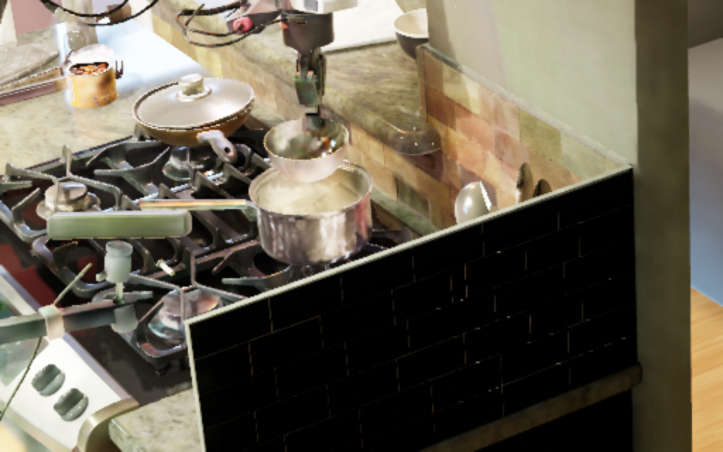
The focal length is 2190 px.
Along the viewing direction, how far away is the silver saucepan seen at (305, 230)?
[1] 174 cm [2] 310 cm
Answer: 2
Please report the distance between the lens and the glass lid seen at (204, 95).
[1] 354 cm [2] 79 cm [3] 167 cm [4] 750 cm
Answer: 1
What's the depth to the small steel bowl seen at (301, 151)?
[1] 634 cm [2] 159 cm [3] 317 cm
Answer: 3
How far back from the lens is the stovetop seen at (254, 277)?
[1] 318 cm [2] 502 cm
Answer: 1
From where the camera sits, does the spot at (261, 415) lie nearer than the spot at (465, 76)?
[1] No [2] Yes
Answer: 2
